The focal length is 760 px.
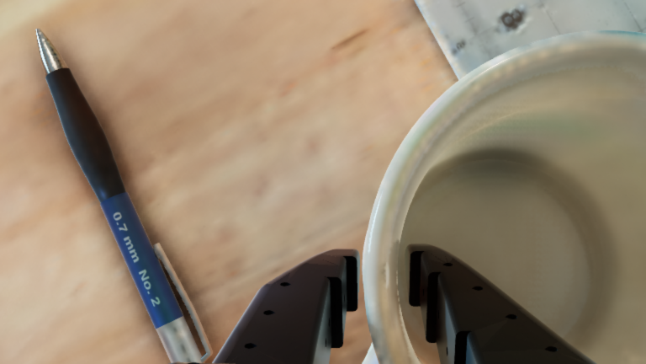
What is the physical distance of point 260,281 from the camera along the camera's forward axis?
0.27 metres

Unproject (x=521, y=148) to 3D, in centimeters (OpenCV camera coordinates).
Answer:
(5.3, -0.9, 20.3)

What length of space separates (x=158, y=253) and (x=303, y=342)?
0.16 meters

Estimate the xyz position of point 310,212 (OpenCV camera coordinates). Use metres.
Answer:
(-0.004, 0.011, 0.267)

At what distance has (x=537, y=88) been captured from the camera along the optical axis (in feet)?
0.45

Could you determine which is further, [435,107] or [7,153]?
[7,153]

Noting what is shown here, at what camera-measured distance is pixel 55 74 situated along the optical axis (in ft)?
0.86

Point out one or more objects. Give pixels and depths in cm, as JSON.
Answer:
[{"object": "mechanical pencil", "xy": [74, 120], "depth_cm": 25.9}]

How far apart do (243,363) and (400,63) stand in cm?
18.4

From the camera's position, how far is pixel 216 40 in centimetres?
27.3

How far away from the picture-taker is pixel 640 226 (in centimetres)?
18.6

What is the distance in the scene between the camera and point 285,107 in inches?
10.66

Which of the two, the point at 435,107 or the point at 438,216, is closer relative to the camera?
the point at 435,107

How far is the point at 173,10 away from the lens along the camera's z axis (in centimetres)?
27.5

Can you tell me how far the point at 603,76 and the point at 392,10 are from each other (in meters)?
0.15

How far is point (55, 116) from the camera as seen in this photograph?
0.27 meters

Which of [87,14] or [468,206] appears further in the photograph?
[87,14]

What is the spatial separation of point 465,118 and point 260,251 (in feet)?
0.49
